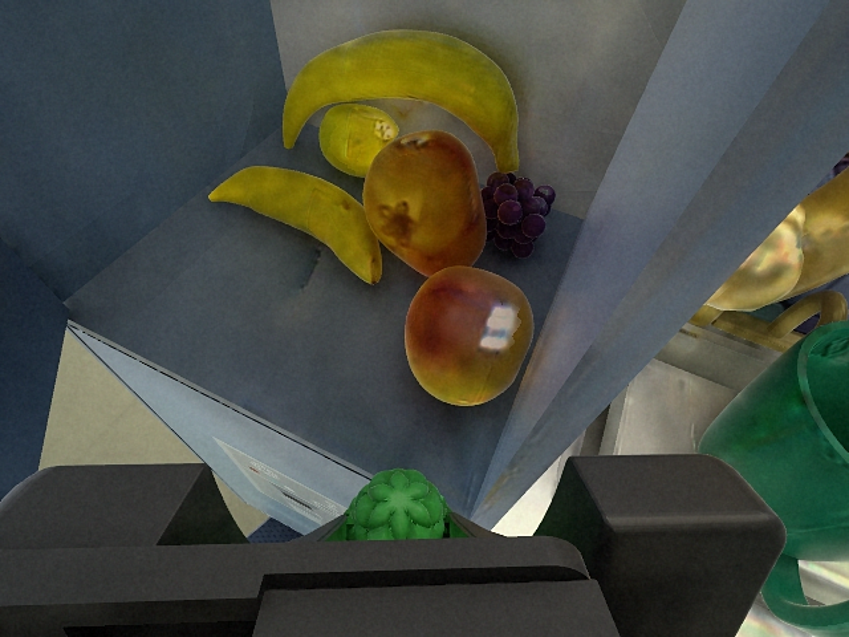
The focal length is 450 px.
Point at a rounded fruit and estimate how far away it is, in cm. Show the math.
Position in the image: (434, 197)
Edges: (366, 218), (480, 190)
Span in the image = √((480 - 366)² + (218 - 190)²) = 117 px
Real span ≈ 6.7 cm
Distance = focal length · real span / span in the image = 450 · 6.7 / 117 = 25.8 cm
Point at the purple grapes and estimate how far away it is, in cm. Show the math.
Position in the image: (522, 215)
Edges: (499, 249), (524, 176)
Span in the image = √((524 - 499)² + (249 - 176)²) = 77 px
Real span ≈ 4.9 cm
Distance = focal length · real span / span in the image = 450 · 4.9 / 77 = 28.6 cm
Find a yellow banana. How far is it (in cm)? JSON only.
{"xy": [414, 72], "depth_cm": 27.2}
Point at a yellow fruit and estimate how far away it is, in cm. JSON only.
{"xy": [260, 187], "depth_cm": 29.1}
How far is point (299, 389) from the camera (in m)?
0.243
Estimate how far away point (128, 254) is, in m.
0.289
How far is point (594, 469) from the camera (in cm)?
5.1
